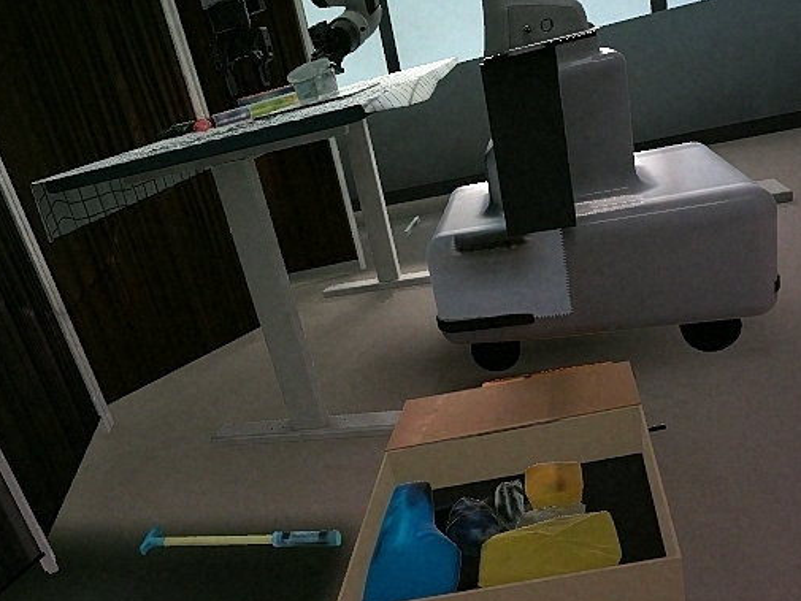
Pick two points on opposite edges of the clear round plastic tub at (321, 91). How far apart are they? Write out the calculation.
True size ~ 9.1 cm
Edges: (296, 92), (335, 80)
Size in the image = sqrt((335 - 296)**2 + (92 - 80)**2) = 41 px
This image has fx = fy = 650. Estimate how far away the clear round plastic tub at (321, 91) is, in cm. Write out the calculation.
Depth = focal length * true size / size in the image = 650 * 9.1 / 41 = 144.3 cm
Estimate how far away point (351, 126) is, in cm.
222.9
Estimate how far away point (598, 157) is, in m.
1.483
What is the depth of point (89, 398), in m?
1.824
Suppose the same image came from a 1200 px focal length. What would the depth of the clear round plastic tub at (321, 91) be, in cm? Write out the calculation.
Depth = focal length * true size / size in the image = 1200 * 9.1 / 41 = 266.3 cm
